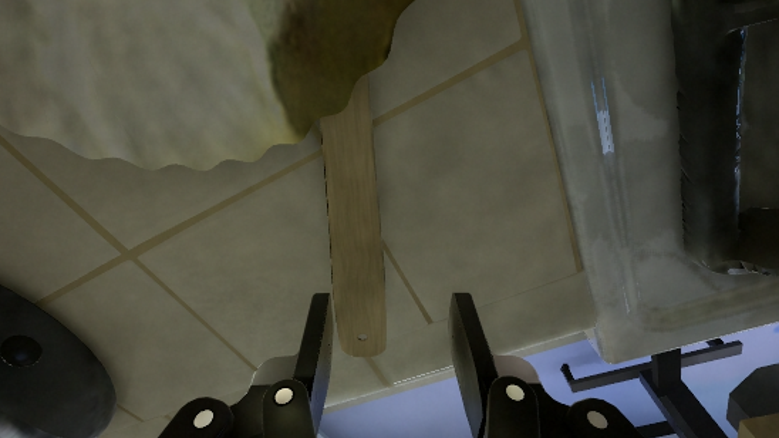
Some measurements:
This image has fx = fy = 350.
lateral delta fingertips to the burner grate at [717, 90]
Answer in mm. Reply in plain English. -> About 111 millimetres right, I think.
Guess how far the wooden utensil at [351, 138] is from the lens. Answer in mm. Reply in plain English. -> Around 130 millimetres.
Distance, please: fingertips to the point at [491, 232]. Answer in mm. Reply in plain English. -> 58 millimetres, roughly.
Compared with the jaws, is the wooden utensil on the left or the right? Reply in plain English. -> It's left for the wooden utensil.
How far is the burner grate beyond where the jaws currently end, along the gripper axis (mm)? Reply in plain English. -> Roughly 29 millimetres ahead of the tips.
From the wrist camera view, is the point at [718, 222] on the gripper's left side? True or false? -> false
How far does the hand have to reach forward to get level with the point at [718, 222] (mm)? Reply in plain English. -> Roughly 27 millimetres ahead of the tips.
